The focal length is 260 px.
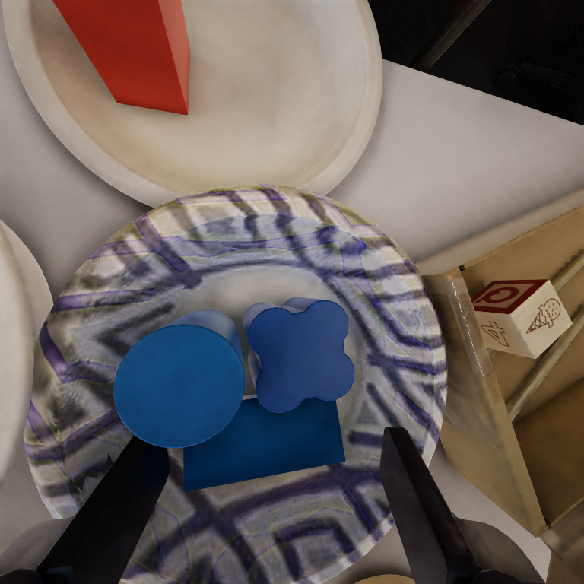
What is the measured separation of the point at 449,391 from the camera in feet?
0.408

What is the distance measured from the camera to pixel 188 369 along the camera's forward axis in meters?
0.062

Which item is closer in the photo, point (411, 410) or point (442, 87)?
point (411, 410)

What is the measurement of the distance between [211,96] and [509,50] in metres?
1.646

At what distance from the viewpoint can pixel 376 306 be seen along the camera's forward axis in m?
0.121

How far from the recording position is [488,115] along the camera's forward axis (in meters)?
0.160

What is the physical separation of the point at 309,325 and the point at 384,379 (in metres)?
0.061

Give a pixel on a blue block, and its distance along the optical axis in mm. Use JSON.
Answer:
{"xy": [188, 399], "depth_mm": 62}

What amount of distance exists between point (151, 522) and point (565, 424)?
0.698 ft

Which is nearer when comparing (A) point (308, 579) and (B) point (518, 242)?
(A) point (308, 579)

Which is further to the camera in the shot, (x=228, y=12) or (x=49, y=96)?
(x=228, y=12)

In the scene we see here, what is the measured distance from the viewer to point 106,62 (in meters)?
0.092

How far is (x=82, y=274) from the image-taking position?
3.14 inches

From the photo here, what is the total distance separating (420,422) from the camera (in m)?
0.108

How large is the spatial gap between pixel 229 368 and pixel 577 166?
10.08 inches

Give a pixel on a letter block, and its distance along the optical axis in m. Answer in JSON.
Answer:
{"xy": [512, 307], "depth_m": 0.122}

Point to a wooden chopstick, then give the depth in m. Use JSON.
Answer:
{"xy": [547, 366], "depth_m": 0.161}

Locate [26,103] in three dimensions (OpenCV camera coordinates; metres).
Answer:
(-0.109, -0.078, 0.108)

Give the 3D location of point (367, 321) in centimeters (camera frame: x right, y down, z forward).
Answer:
(3.7, 1.4, 13.0)

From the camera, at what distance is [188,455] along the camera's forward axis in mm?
91
